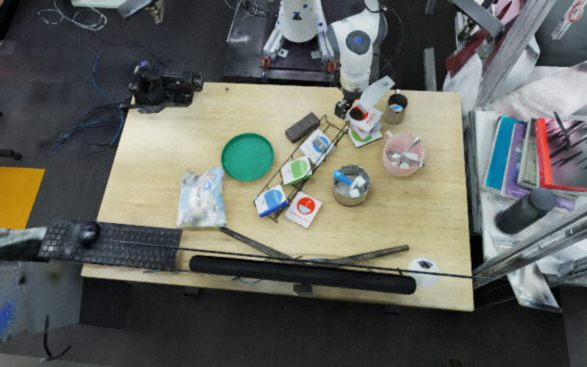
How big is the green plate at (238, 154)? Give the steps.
Actual size: about 18.5 cm
Edge pixels: (221, 157), (274, 157)
Apparent size = 274 - 221 = 53 px
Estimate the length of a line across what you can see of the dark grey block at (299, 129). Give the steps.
Actual size: about 13.0 cm
Edge pixels: (287, 138), (317, 117)
Apparent size = sqrt((317 - 287)^2 + (138 - 117)^2) = 37 px
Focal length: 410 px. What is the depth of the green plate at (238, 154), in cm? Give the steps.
Distance from the camera = focal length * actual size / apparent size = 410 * 18.5 / 53 = 143.1 cm
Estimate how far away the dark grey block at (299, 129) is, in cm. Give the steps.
Distance from the camera = focal length * actual size / apparent size = 410 * 13.0 / 37 = 144.1 cm
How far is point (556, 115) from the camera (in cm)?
129.1
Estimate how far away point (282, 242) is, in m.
1.318
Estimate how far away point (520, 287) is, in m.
1.209
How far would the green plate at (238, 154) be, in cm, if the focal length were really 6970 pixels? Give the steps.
Distance from the camera = focal length * actual size / apparent size = 6970 * 18.5 / 53 = 2432.9 cm
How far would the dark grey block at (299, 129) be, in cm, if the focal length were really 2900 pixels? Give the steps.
Distance from the camera = focal length * actual size / apparent size = 2900 * 13.0 / 37 = 1018.9 cm
